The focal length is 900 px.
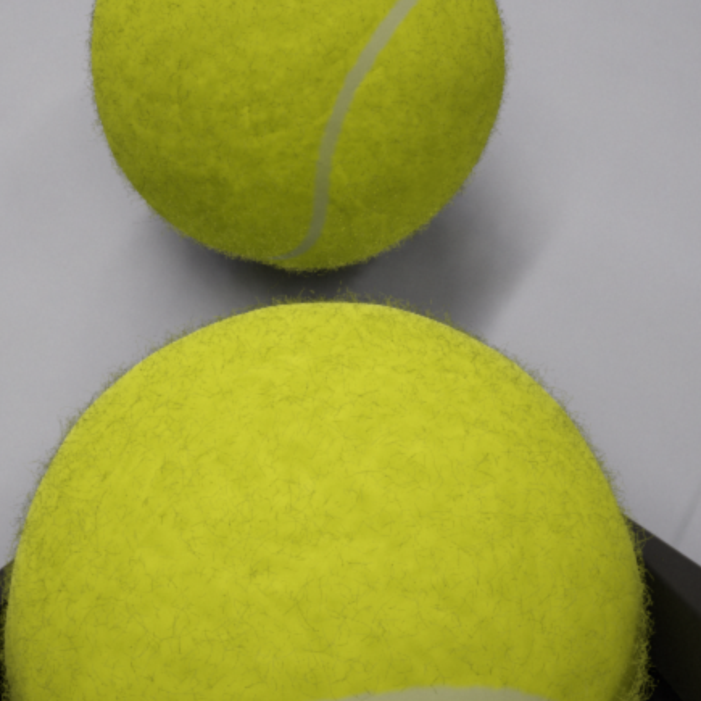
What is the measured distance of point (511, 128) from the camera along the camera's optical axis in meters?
0.183

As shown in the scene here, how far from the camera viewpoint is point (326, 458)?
73 millimetres

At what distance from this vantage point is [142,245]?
0.548 ft

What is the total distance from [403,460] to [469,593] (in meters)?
0.011

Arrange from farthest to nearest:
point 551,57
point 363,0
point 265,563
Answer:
point 551,57 → point 363,0 → point 265,563

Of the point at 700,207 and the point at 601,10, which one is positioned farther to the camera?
the point at 601,10

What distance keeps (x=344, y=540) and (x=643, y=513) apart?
8.4cm

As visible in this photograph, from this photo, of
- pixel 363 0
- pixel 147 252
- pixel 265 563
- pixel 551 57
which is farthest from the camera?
pixel 551 57

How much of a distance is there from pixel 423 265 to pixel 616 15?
0.084 meters

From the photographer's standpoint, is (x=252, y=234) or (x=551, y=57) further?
(x=551, y=57)

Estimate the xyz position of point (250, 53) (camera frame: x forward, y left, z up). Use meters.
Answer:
(0.113, 0.013, 0.038)

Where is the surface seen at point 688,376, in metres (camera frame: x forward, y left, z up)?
(0.152, -0.057, -0.004)

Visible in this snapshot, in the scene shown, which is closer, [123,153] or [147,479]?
[147,479]

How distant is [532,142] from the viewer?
0.181 meters

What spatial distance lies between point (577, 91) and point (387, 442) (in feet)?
0.452

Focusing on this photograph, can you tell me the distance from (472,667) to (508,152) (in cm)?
12.9

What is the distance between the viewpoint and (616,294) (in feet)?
0.529

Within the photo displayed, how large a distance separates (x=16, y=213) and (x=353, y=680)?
13.3cm

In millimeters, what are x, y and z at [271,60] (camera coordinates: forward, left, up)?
(113, 10, 37)

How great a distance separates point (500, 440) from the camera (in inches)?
3.09

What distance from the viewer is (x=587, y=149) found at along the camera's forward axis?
180 mm

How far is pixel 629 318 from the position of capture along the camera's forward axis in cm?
15.9

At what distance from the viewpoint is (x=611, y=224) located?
170mm
